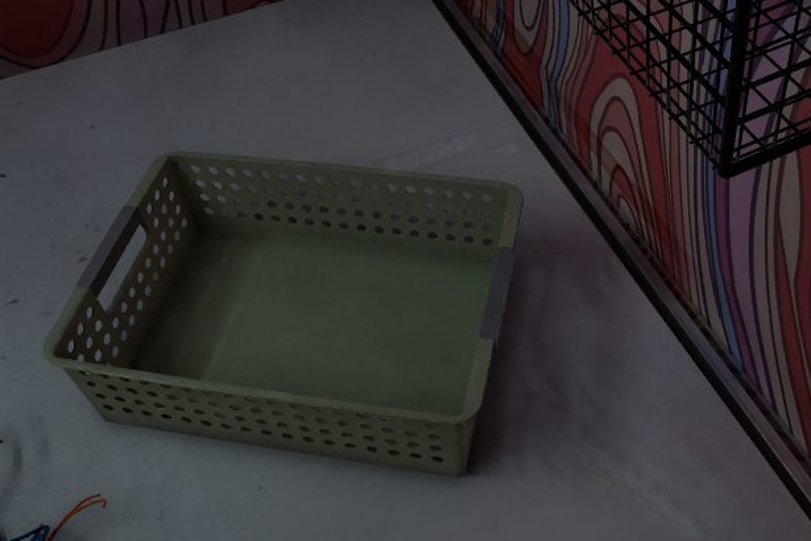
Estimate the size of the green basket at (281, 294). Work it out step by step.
True span ≈ 29.7 cm
Edge pixels: (87, 266), (499, 333)
Span in the image = sqrt((499 - 87)^2 + (333 - 266)^2) = 417 px
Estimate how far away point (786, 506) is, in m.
0.584
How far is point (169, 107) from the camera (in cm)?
90.9
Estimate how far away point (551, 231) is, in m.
0.759
